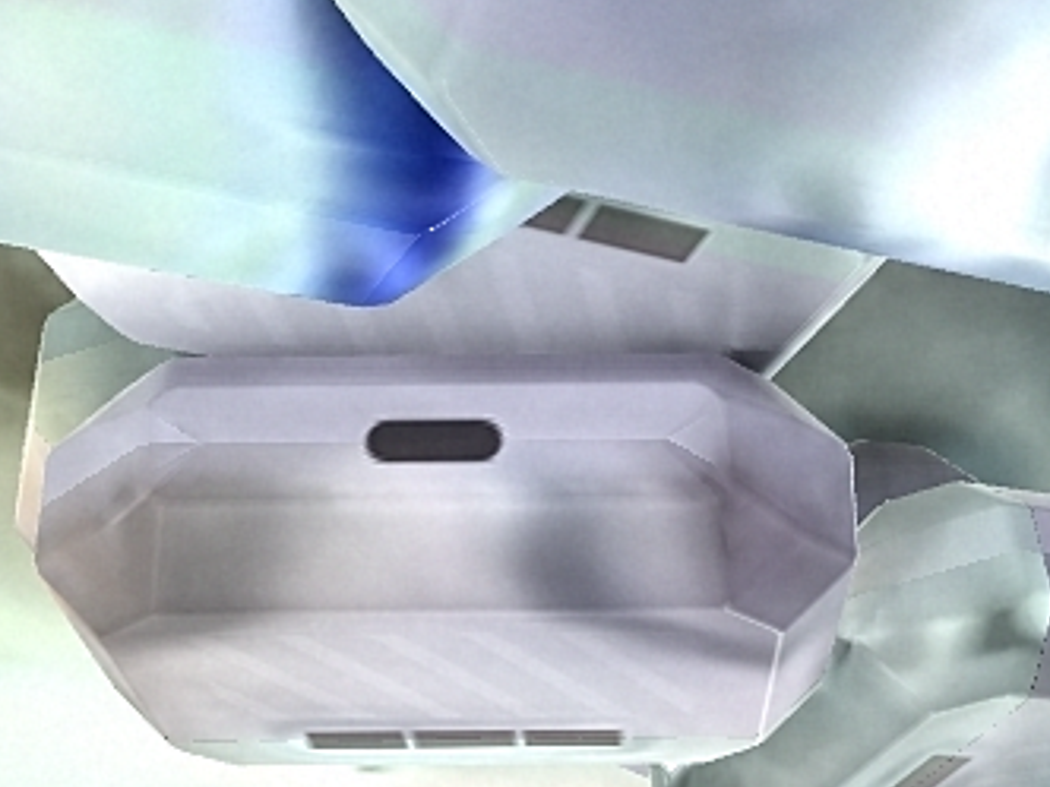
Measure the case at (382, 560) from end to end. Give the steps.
True size ≈ 5.7 cm
Edge pixels: (35, 563), (856, 556)
Size in pixels = √((856 − 35)² + (563 − 556)²) = 821 px
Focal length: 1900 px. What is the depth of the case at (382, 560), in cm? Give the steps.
Depth = focal length × true size / size in pixels = 1900 × 5.7 / 821 = 13.2 cm
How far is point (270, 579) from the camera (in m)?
0.13
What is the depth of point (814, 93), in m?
0.07
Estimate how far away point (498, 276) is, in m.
0.13
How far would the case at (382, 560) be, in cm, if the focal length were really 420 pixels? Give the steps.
Depth = focal length × true size / size in pixels = 420 × 5.7 / 821 = 2.9 cm
